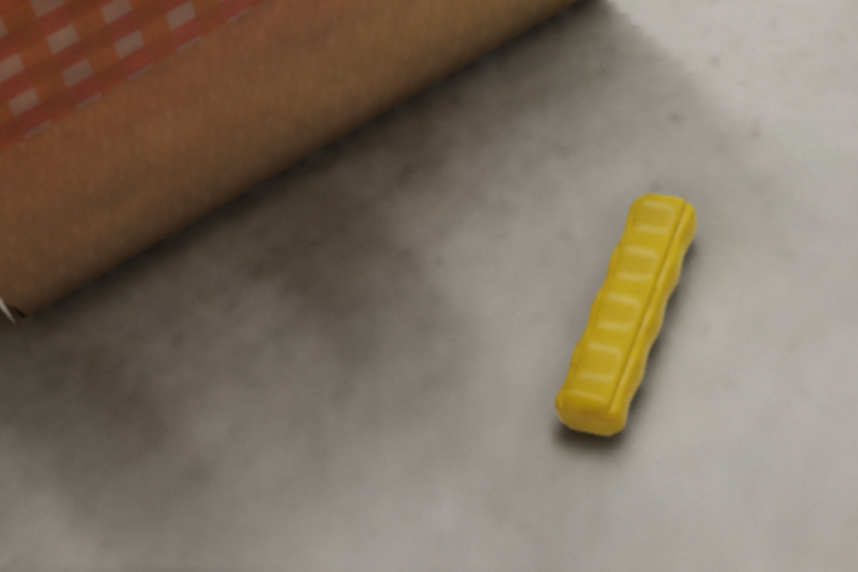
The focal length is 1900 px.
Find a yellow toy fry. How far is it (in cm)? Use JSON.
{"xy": [588, 384], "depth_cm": 34.5}
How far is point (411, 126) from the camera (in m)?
0.408
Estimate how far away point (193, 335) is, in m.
0.383
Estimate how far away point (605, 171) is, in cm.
39.1
